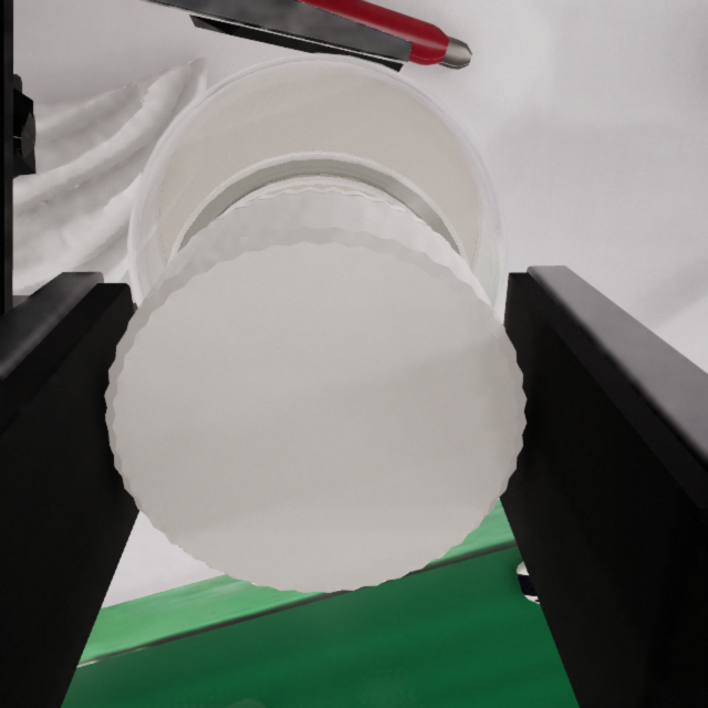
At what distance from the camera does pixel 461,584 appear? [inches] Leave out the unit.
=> 14.4
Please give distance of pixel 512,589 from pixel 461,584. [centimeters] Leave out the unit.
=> 2.9
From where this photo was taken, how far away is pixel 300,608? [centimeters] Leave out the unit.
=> 36.8
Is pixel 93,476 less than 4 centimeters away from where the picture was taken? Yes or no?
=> No.
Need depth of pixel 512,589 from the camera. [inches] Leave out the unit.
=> 14.5
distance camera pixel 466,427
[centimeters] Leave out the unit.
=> 6.0
